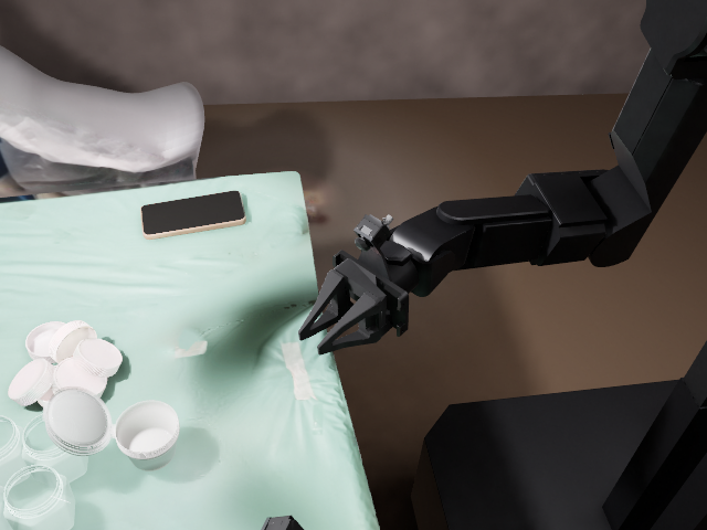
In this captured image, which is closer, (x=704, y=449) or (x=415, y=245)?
(x=415, y=245)

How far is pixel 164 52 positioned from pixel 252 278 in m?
1.441

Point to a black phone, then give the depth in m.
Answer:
(230, 211), 1.153 m

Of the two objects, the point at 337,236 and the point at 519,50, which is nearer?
the point at 337,236

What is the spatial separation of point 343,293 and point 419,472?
64.0 centimetres

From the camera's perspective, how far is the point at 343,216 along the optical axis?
2046mm

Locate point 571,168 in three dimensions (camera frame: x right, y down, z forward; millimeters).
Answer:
(690, -306, 2281)

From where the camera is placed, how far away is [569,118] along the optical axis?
8.170 ft

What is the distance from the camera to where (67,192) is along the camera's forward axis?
1.180 meters

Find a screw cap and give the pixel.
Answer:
(99, 350)

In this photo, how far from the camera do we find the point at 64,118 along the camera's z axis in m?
1.301

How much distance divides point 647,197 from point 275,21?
1627mm

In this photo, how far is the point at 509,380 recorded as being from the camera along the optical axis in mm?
1666

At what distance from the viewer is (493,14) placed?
92.15 inches

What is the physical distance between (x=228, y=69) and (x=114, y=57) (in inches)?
13.45

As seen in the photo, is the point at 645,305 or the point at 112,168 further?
the point at 645,305

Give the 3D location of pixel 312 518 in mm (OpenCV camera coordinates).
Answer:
(-46, 280, 807)

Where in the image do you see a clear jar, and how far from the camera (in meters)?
(44, 491), 0.809 meters

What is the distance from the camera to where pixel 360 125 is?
2381mm

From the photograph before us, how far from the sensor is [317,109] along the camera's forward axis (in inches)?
95.72
